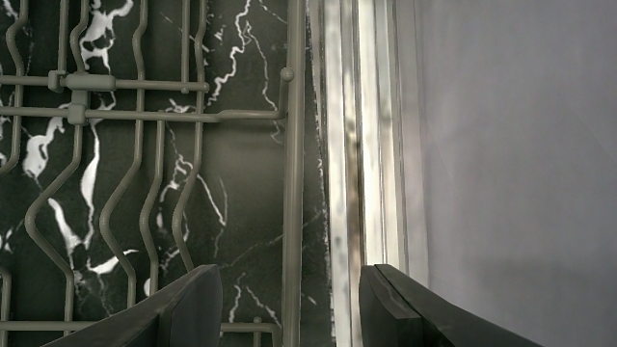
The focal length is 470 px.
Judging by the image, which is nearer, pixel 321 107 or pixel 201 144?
pixel 201 144

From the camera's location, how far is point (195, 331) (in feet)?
0.314

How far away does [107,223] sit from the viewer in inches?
7.49

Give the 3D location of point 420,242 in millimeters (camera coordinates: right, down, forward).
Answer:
(67, 41, 284)

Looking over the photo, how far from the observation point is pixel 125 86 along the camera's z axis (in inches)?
9.01

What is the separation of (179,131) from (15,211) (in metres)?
0.089

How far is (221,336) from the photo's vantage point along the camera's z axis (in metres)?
0.237

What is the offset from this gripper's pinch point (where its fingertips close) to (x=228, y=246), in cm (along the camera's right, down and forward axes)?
(-3.8, 1.8, 12.5)

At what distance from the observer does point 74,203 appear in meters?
0.236

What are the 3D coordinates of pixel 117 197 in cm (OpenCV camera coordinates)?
(-8.1, 1.0, 20.1)

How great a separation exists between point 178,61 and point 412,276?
0.179m

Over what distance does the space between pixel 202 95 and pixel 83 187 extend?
75 mm

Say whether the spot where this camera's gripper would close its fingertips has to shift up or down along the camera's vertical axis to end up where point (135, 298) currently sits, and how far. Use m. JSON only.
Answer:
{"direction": "down", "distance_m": 0.043}

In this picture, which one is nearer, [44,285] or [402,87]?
[44,285]

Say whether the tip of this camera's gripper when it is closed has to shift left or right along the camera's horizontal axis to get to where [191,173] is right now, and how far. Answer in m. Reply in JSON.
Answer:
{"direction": "left", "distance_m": 0.052}

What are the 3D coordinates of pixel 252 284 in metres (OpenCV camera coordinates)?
(-0.029, 0.056, 0.240)

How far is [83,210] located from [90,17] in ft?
0.322

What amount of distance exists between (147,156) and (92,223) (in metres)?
0.043

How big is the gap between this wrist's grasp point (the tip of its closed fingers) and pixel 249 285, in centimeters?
13.3

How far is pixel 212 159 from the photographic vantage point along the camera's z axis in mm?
242

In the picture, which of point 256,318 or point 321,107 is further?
point 321,107

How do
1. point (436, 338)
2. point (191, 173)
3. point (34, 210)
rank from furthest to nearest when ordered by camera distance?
point (191, 173), point (34, 210), point (436, 338)

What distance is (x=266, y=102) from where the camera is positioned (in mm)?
246

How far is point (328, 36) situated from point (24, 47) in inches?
6.18

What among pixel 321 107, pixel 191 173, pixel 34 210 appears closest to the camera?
pixel 34 210

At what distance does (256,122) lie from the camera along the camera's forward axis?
0.804 feet

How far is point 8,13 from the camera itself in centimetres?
24.0
